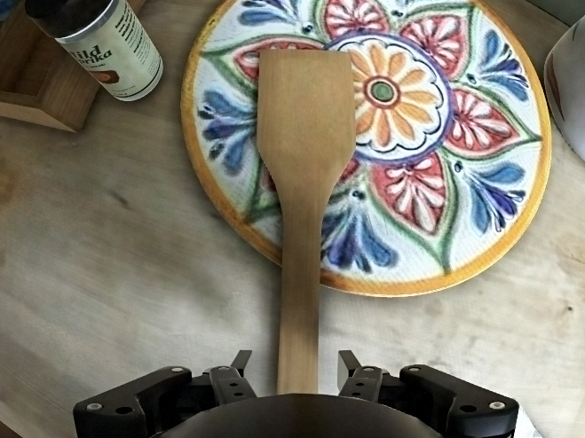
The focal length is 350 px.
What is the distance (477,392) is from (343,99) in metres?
0.177

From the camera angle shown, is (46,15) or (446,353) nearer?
(46,15)

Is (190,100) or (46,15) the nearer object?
(46,15)

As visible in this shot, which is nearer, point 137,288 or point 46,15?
point 46,15

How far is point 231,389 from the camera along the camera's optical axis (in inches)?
3.99

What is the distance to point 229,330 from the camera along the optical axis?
0.208 meters

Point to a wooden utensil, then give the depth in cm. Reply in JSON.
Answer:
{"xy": [288, 94], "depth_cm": 20.9}

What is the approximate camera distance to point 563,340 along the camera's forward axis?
20.4 cm

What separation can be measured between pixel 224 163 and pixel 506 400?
0.184 meters

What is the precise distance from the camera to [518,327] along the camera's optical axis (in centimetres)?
20.7

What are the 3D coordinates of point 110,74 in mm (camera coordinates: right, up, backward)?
(-113, 91, -184)

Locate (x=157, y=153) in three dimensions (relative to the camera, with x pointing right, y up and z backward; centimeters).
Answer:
(-9.2, 4.5, -22.2)

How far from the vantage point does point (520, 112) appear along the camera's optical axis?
210mm

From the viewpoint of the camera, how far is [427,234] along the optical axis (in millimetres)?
202

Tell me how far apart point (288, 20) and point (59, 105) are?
0.172 metres

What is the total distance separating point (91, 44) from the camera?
152 mm

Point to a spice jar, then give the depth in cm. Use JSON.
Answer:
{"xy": [104, 43], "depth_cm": 15.7}

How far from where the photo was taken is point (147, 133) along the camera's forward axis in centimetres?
22.4

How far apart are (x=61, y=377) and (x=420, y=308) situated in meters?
0.264
